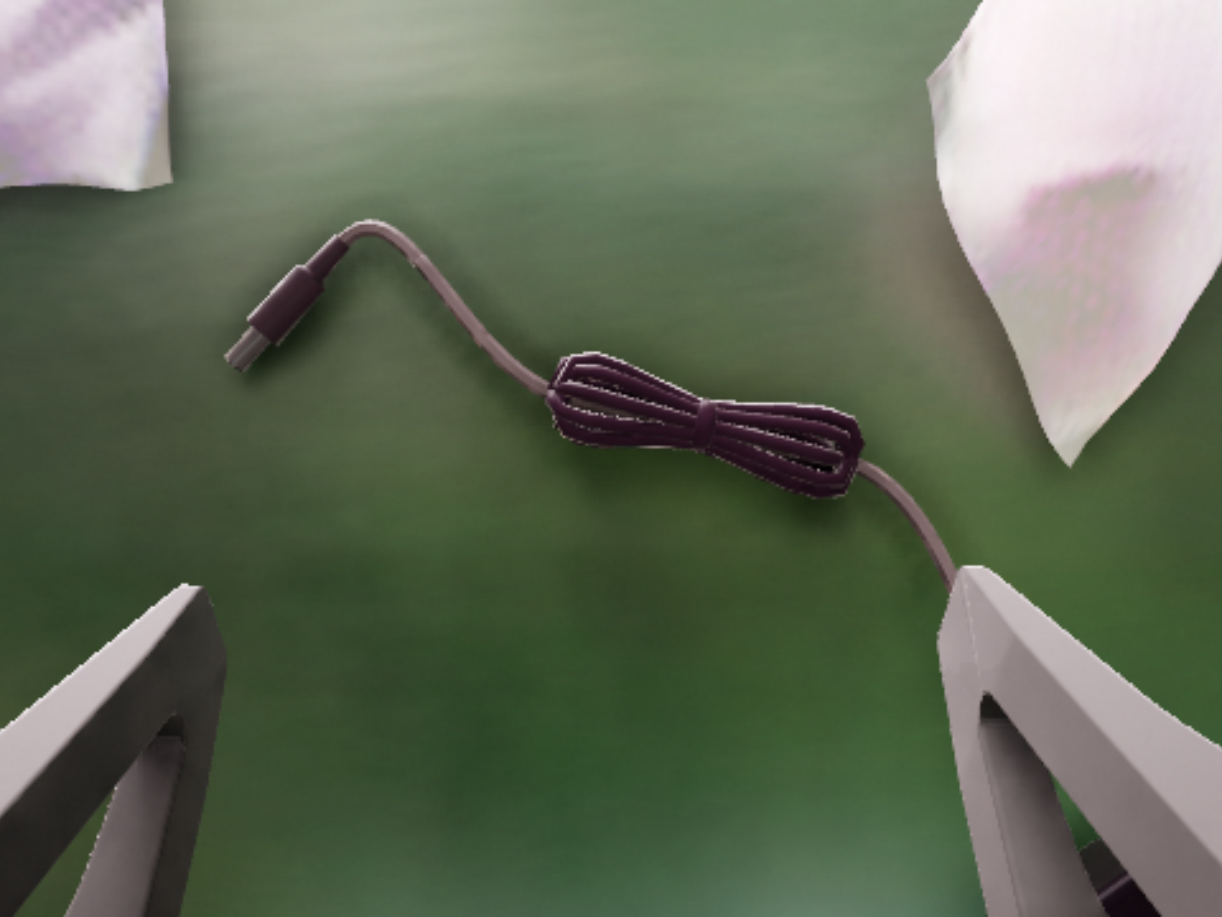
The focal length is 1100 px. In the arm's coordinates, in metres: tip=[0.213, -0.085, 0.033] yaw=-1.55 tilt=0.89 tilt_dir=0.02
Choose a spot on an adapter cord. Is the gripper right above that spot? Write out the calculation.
Adapter cord: pixel (754, 449)
Going straight down, the gripper lands at: (580, 639)
Error right in the image ≈ 0.037 m
Error up in the image ≈ 0.039 m
Image right, in the arm's axes = (cos(yaw), sin(yaw)) = (cos(-1.55), sin(-1.55)) = (0.021, -1.000)
Image up, in the arm's axes = (-sin(yaw), cos(yaw)) = (1.000, 0.021)
Move = error right × image right + error up × image up = 0.037 × (0.021, -1.000) + 0.039 × (1.000, 0.021) = (0.040, -0.036) m
Goal = tip + move = (0.213, -0.085) + (0.040, -0.036) = (0.253, -0.121) m
Length of the move = √(0.040² + (-0.036)²) = 0.054 m
Lined up (within 0.02 m)? 0.054 ≥ 0.02, so no
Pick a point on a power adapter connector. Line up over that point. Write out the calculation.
Power adapter connector: pixel (248, 350)
Going straight down, the gripper lands at: (580, 639)
Error right in the image ≈ -0.076 m
Error up in the image ≈ 0.064 m
Image right, in the arm's axes = (cos(yaw), sin(yaw)) = (cos(-1.55), sin(-1.55)) = (0.021, -1.000)
Image up, in the arm's axes = (-sin(yaw), cos(yaw)) = (1.000, 0.021)
Move = error right × image right + error up × image up = -0.076 × (0.021, -1.000) + 0.064 × (1.000, 0.021) = (0.062, 0.077) m
Goal = tip + move = (0.213, -0.085) + (0.062, 0.077) = (0.275, -0.008) m
Length of the move = √(0.062² + 0.077²) = 0.099 m
Lined up to begin with (within 0.02 m)? 0.099 ≥ 0.02, so no
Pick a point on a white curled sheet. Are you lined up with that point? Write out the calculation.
White curled sheet: pixel (1131, 222)
Going straight down, the gripper lands at: (580, 639)
Error right in the image ≈ 0.113 m
Error up in the image ≈ 0.084 m
Image right, in the arm's axes = (cos(yaw), sin(yaw)) = (cos(-1.55), sin(-1.55)) = (0.021, -1.000)
Image up, in the arm's axes = (-sin(yaw), cos(yaw)) = (1.000, 0.021)
Move = error right × image right + error up × image up = 0.113 × (0.021, -1.000) + 0.084 × (1.000, 0.021) = (0.086, -0.111) m
Goal = tip + move = (0.213, -0.085) + (0.086, -0.111) = (0.299, -0.196) m
Length of the move = √(0.086² + (-0.111)²) = 0.140 m
Lined up (within 0.02 m)? 0.140 ≥ 0.02, so no
